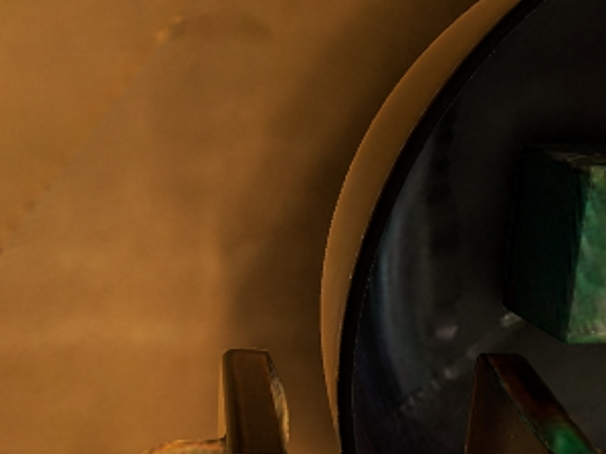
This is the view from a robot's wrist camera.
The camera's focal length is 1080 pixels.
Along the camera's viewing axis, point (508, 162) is 259 mm out.
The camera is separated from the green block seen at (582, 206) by 236 mm.
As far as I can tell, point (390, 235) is 251 mm from the camera.
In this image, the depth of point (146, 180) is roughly 236 mm.
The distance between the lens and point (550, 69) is 255 mm.
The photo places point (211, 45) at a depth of 233 mm.
